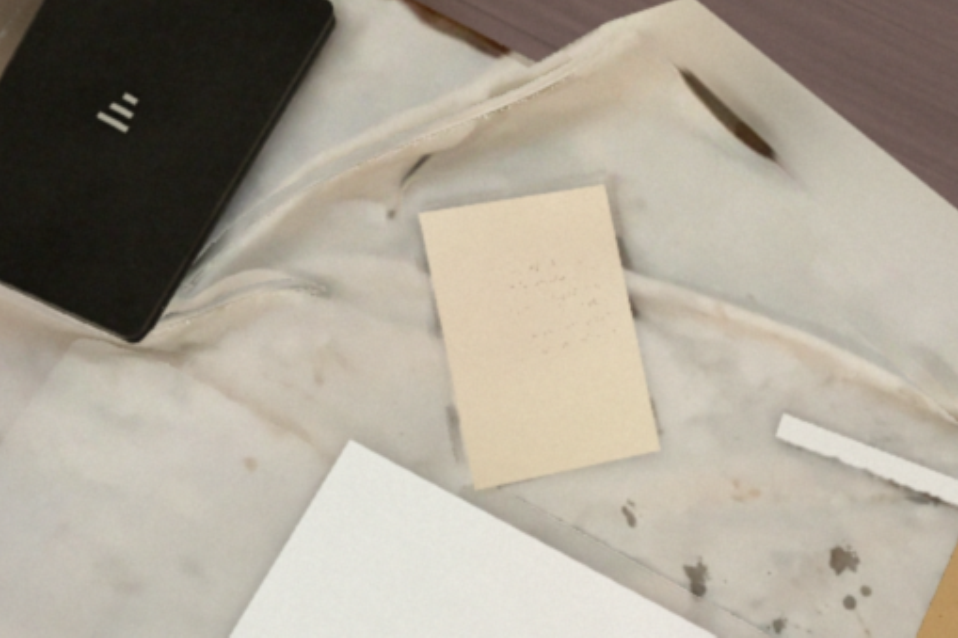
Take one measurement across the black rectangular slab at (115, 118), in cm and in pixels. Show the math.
Physical size ≈ 22.1 cm
Opposite edges: (9, 60), (238, 186)
Size in pixels = √((238 - 9)² + (186 - 60)²) = 261 px
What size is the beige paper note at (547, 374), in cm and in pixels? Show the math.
Physical size ≈ 22.2 cm
Opposite edges: (512, 199), (567, 470)
Size in pixels = √((567 - 512)² + (470 - 199)²) = 277 px
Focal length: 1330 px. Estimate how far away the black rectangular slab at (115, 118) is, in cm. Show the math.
Depth = focal length × physical size / size in pixels = 1330 × 22.1 / 261 = 112.6 cm
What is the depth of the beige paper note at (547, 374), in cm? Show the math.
Depth = focal length × physical size / size in pixels = 1330 × 22.2 / 277 = 106.6 cm
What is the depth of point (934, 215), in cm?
107.3
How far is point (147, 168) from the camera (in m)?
1.05
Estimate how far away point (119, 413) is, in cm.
101.6
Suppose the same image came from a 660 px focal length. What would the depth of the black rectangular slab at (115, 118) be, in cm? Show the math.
Depth = focal length × physical size / size in pixels = 660 × 22.1 / 261 = 55.9 cm
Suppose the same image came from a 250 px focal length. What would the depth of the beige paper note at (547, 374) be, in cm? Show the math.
Depth = focal length × physical size / size in pixels = 250 × 22.2 / 277 = 20.0 cm
